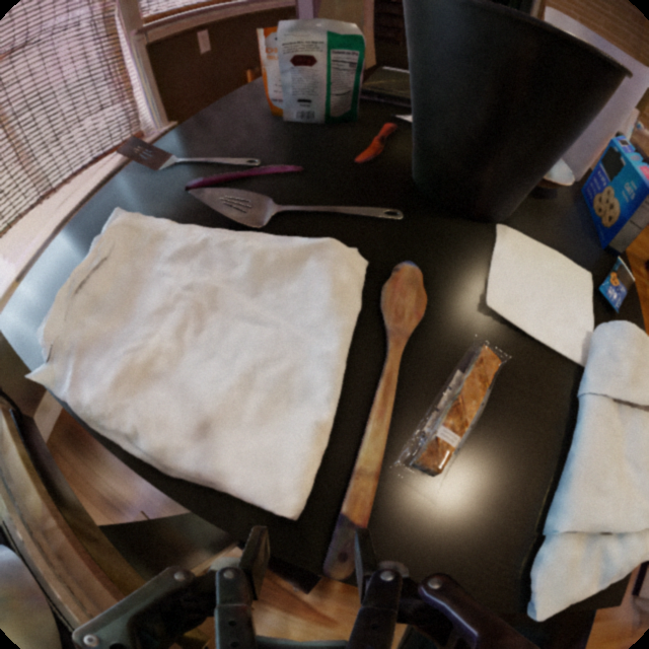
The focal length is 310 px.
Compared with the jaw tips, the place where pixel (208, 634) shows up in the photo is lower.
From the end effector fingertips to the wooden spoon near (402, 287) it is 240 millimeters.
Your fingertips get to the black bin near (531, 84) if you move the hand 183 millimeters to the right, 316 millimeters up and 10 millimeters forward.
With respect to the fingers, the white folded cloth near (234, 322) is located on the left.
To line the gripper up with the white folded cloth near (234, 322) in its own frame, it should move 77 millimeters to the left and 121 millimeters up.
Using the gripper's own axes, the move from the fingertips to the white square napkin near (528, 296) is 244 millimeters to the right, 153 millimeters up and 160 millimeters forward.
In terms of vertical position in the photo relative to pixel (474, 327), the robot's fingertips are further down.
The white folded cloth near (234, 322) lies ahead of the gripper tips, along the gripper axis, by 140 millimeters.
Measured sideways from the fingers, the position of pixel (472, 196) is 185 millimeters to the right.
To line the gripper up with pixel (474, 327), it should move 159 millimeters to the right and 117 millimeters up.
